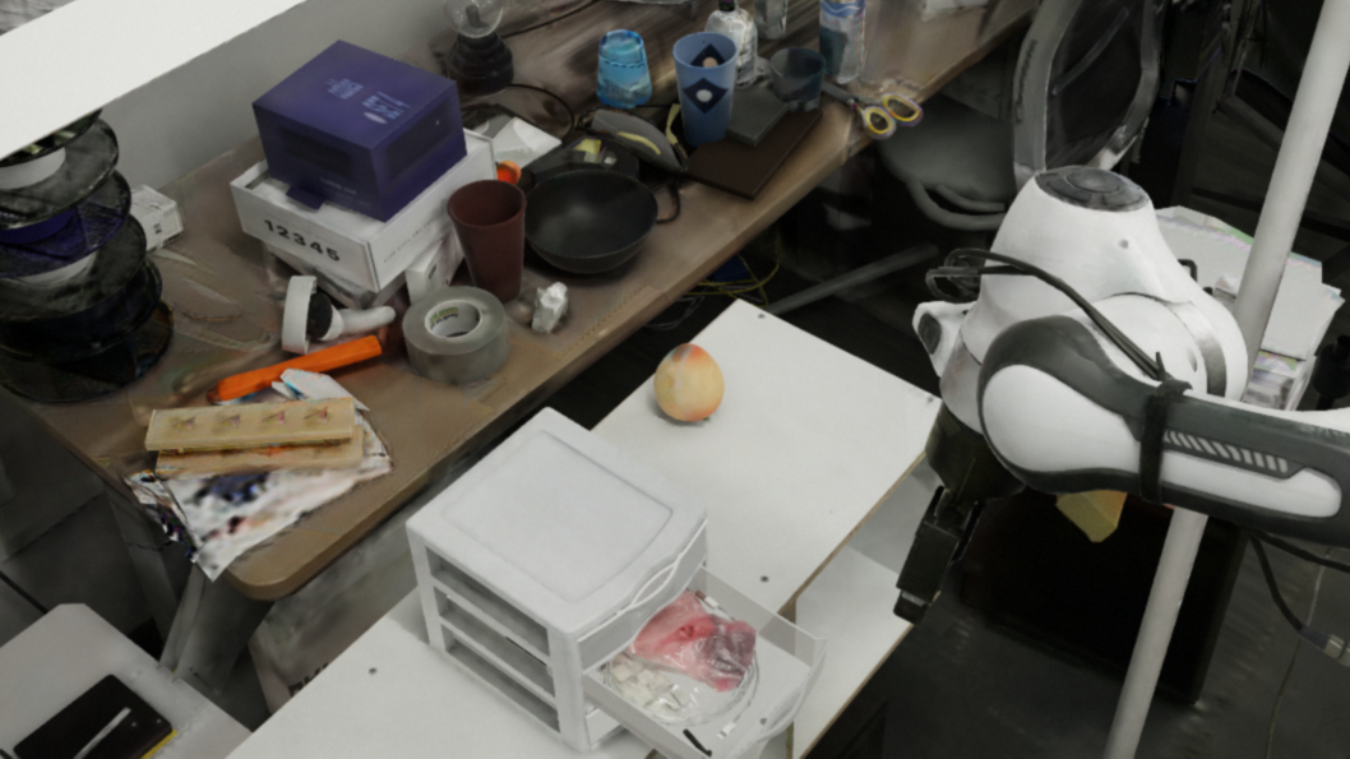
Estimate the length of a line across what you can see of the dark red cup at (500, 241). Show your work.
Real size ~ 7.7 cm
Opposite edges: (458, 239), (524, 243)
Apparent size = sqrt((524 - 458)**2 + (243 - 239)**2) = 66 px
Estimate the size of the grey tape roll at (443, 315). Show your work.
Real size ~ 11.6 cm
Opposite edges: (405, 345), (507, 325)
Apparent size = sqrt((507 - 405)**2 + (345 - 325)**2) = 104 px
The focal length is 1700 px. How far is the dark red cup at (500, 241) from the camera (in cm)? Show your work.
Depth = focal length * real size / apparent size = 1700 * 7.7 / 66 = 198.3 cm
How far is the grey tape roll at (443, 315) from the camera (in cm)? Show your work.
Depth = focal length * real size / apparent size = 1700 * 11.6 / 104 = 189.6 cm
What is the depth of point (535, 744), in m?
1.50
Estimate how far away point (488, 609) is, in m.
1.46
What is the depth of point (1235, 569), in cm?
229.2
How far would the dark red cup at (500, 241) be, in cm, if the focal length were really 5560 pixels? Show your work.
Depth = focal length * real size / apparent size = 5560 * 7.7 / 66 = 648.7 cm
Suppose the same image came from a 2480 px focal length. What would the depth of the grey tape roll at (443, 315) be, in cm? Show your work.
Depth = focal length * real size / apparent size = 2480 * 11.6 / 104 = 276.6 cm
